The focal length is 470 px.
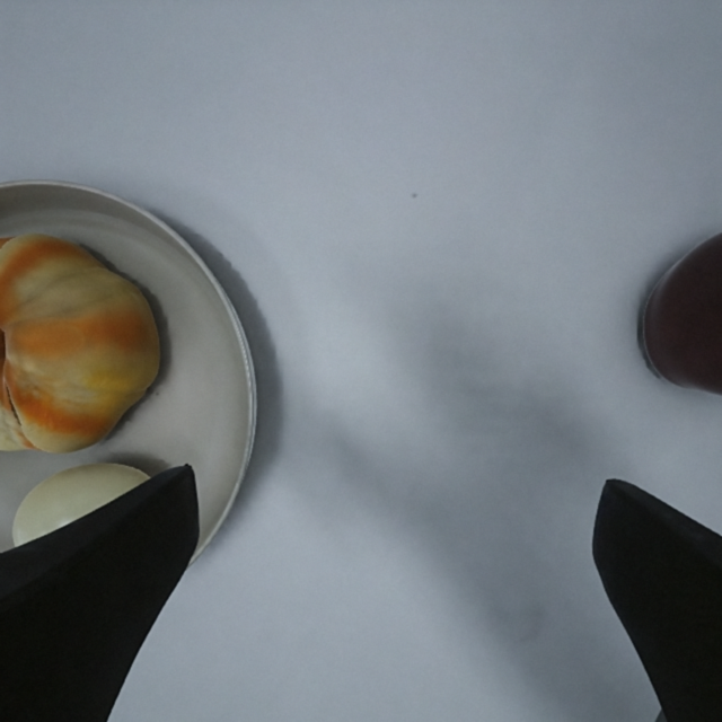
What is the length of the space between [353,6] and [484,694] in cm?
35.7

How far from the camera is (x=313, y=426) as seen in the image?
244 mm

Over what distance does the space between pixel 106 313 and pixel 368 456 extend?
0.140 meters

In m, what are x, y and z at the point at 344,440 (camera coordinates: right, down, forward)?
(-0.008, 0.041, 0.243)

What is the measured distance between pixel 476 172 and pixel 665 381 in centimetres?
14.0

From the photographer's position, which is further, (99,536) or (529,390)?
(529,390)

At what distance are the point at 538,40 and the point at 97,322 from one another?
0.248m

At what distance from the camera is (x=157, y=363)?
0.770 ft

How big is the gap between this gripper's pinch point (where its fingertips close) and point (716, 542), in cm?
6.7

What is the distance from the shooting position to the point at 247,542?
0.813 feet

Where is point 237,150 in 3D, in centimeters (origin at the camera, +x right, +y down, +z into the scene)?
(-6.4, -10.9, 24.3)

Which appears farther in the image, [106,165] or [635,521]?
[106,165]

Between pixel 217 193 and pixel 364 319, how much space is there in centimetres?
10.1

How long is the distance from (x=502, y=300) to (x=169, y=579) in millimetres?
190

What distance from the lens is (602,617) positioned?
23.7 cm

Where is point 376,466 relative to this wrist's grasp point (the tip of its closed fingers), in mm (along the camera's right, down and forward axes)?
(0, 18, 122)

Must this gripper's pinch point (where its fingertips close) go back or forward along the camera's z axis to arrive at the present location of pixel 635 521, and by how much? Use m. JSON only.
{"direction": "back", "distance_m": 0.022}

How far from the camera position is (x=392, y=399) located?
0.241 meters

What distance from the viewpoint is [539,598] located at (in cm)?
23.9

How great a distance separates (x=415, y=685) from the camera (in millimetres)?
244

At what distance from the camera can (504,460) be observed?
0.238 meters

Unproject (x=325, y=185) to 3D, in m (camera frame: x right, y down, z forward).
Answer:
(-0.018, -0.090, 0.241)

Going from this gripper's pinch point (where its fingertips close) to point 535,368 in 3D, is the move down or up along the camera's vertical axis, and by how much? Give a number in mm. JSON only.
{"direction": "up", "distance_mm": 33}

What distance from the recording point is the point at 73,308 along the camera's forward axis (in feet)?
0.662
